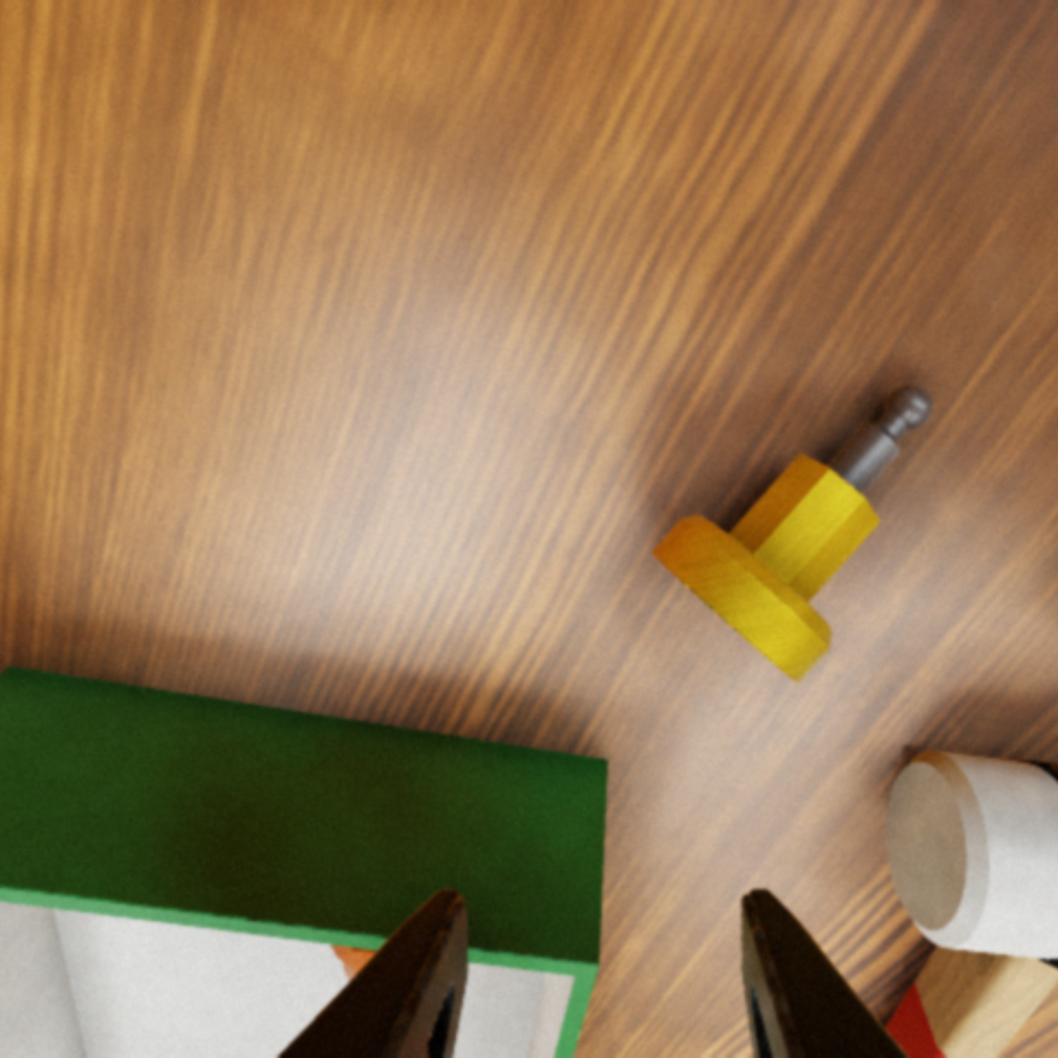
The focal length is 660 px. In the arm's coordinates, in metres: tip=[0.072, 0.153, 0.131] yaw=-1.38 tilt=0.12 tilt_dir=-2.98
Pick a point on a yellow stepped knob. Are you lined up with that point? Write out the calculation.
Yellow stepped knob: pixel (754, 587)
Spot straight below the gripper: (612, 648)
Offset right in the image ≈ 0.027 m
Offset up in the image ≈ 0.038 m
Image right, in the arm's axes = (cos(yaw), sin(yaw)) = (cos(-1.38), sin(-1.38)) = (0.190, -0.982)
Image up, in the arm's axes = (-sin(yaw), cos(yaw)) = (0.982, 0.190)
Move = offset right · image right + offset up · image up = 0.027 · (0.190, -0.982) + 0.038 · (0.982, 0.190) = (0.042, -0.019) m
Goal = tip + move = (0.072, 0.153) + (0.042, -0.019) = (0.114, 0.134) m
Distance to move = √(0.042² + (-0.019)²) = 0.046 m
Lined up (within 0.02 m)? 0.046 ≥ 0.02, so no
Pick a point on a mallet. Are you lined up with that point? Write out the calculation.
Mallet: pixel (1019, 895)
Spot straight below the gripper: (612, 648)
Offset right in the image ≈ 0.085 m
Offset up in the image ≈ -0.032 m
Image right, in the arm's axes = (cos(yaw), sin(yaw)) = (cos(-1.38), sin(-1.38)) = (0.190, -0.982)
Image up, in the arm's axes = (-sin(yaw), cos(yaw)) = (0.982, 0.190)
Move = offset right · image right + offset up · image up = 0.085 · (0.190, -0.982) + (-0.032) · (0.982, 0.190) = (-0.015, -0.090) m
Goal = tip + move = (0.072, 0.153) + (-0.015, -0.090) = (0.057, 0.063) m
Distance to move = √((-0.015)² + (-0.090)²) = 0.091 m
Lined up (within 0.02 m)? 0.091 ≥ 0.02, so no
